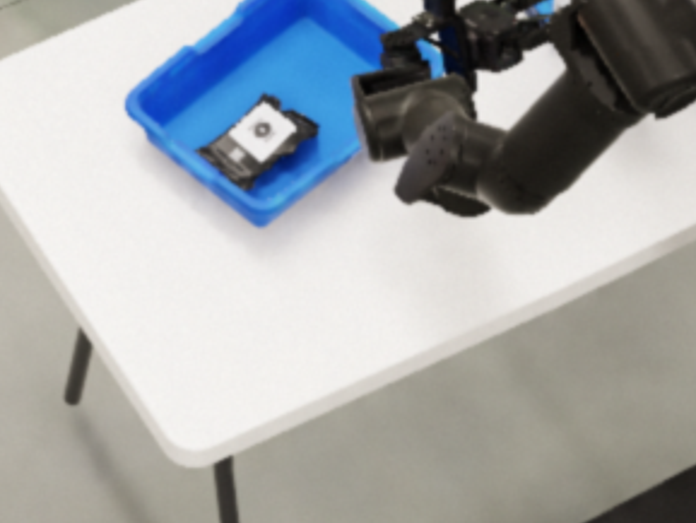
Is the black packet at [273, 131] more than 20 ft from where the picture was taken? No
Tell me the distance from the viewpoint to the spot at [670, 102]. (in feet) Around 11.2 ft.
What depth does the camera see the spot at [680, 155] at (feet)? It's roughly 13.8 ft from the lens.
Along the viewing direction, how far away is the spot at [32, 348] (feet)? 16.1 ft or so.
